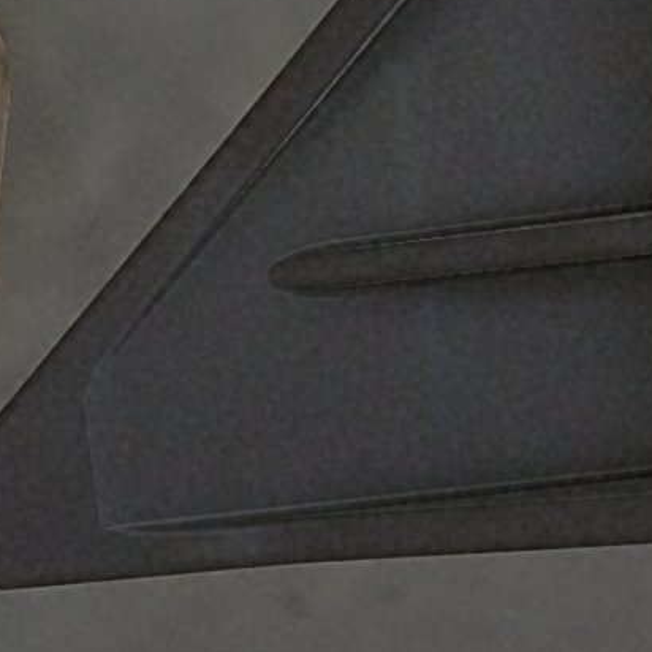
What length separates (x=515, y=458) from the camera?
0.815 feet

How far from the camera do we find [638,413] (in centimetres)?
24.7

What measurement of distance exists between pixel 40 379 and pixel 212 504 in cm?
1.8

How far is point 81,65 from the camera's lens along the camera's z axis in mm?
576

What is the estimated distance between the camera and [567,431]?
0.248 metres

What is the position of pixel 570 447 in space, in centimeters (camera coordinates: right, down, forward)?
(2.0, 1.0, 24.8)

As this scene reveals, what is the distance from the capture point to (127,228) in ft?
1.978

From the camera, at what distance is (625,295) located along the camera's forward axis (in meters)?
0.246

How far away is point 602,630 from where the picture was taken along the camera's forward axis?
26.94 inches

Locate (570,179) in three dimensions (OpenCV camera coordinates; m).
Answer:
(0.020, -0.012, 0.246)

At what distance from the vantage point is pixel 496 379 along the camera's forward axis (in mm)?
248

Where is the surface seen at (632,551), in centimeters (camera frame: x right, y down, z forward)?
(6.8, 5.0, 66.7)

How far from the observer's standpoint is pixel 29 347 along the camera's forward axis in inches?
24.56
